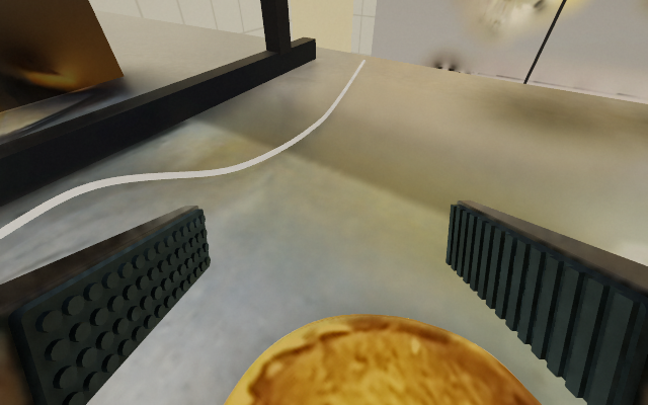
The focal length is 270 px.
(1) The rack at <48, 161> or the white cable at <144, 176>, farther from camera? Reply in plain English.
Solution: I'd go with the rack.
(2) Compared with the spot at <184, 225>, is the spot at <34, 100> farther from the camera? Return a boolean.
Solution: true
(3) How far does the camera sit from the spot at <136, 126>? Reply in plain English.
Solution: Somewhere near 254 mm.
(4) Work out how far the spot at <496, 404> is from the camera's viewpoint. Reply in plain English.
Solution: Its depth is about 95 mm.
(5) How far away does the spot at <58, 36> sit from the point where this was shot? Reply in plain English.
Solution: It's 319 mm away.
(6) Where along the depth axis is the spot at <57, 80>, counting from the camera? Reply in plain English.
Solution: About 331 mm.
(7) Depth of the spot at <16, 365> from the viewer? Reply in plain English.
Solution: I'd say 40 mm.
